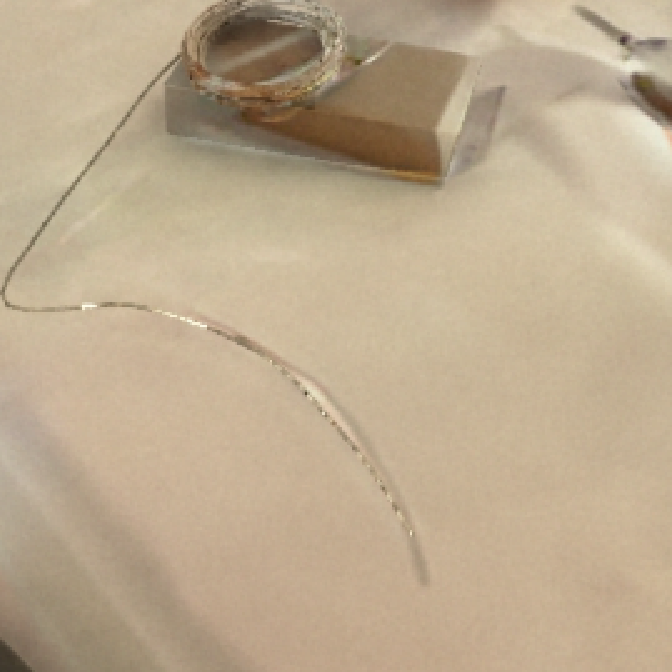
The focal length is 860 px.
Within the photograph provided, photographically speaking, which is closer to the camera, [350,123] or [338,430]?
[338,430]

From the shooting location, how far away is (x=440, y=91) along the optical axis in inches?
10.58

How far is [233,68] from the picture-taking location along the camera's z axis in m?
0.277

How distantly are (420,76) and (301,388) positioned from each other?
0.113 metres

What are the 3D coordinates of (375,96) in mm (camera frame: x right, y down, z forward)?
(13, -77, 268)

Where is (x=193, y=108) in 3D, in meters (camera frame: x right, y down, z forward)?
(-0.046, -0.074, 0.278)

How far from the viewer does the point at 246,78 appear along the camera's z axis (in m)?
0.274

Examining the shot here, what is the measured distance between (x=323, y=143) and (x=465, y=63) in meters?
0.055

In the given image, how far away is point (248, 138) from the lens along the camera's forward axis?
11.14 inches

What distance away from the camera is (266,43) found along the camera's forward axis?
0.285m

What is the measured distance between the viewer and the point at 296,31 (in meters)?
0.288

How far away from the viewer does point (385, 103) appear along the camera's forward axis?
26.6 centimetres

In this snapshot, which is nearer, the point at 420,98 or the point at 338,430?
the point at 338,430

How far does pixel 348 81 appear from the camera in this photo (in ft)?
0.894

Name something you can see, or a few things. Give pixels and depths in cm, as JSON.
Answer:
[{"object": "brown block", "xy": [425, 113], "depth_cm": 26.3}]

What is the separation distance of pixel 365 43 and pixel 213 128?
0.192 feet

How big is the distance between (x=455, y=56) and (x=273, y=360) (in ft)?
0.403

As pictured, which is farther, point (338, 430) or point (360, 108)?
point (360, 108)
